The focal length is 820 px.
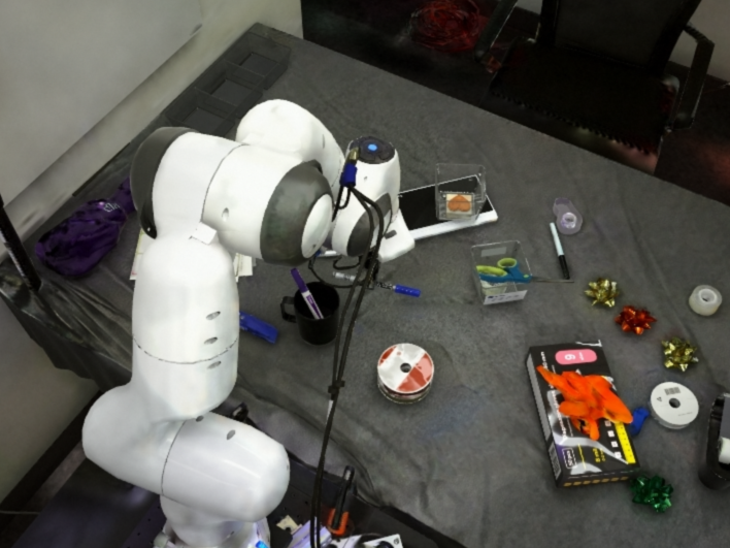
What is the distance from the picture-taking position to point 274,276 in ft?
5.329

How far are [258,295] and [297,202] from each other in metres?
0.825

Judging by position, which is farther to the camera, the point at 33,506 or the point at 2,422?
the point at 33,506

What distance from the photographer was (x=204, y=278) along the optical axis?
0.788m

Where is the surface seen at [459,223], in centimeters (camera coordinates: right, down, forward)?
(19.3, -10.4, 168.4)

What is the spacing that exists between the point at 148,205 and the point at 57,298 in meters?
0.849

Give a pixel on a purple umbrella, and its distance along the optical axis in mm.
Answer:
(86, 249), 1580 mm

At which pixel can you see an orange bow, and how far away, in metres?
(641,322), 1.555 metres

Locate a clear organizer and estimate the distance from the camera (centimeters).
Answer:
(256, 67), 196.7 centimeters

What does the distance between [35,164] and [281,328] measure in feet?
1.858

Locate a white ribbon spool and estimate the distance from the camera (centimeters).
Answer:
[687, 405], 144.8 centimeters

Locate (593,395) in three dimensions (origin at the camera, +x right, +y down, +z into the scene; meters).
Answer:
(0.384, 0.204, 1.385)

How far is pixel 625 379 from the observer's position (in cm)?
149.9

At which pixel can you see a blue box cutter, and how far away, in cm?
[262, 332], 153.8 cm

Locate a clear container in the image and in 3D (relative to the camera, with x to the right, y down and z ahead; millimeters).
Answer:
[496, 252], at (255, -42, 1595)

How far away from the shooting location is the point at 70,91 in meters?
1.566

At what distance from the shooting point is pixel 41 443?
6.700ft

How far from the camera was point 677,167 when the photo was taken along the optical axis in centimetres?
276.3

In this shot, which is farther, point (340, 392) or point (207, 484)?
point (340, 392)

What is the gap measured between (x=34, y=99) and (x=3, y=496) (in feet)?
3.384

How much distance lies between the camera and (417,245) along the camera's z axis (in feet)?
5.491

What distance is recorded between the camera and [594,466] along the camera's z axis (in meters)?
1.343
